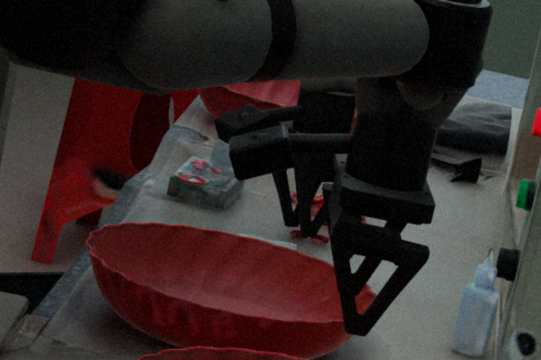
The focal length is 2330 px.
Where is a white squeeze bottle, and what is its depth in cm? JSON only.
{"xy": [472, 315], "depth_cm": 201.9}
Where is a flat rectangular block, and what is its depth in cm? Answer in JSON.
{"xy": [198, 176], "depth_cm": 234.5}
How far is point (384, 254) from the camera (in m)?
1.574
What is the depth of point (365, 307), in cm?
196.7
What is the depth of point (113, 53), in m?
1.345
